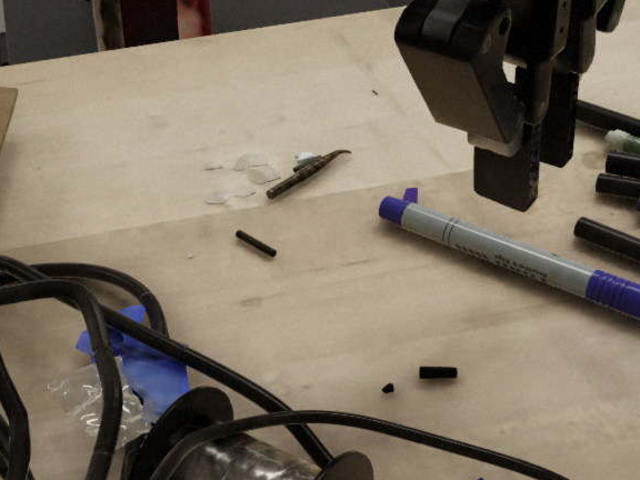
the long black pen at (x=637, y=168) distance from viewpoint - 57.4 centimetres
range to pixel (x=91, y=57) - 67.8 centimetres
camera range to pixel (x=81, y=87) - 65.9 centimetres
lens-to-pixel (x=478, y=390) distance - 50.1 centimetres
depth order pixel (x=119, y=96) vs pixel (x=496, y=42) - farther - Pixel (x=119, y=96)
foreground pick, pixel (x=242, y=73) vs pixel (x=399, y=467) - Pixel (x=399, y=467)
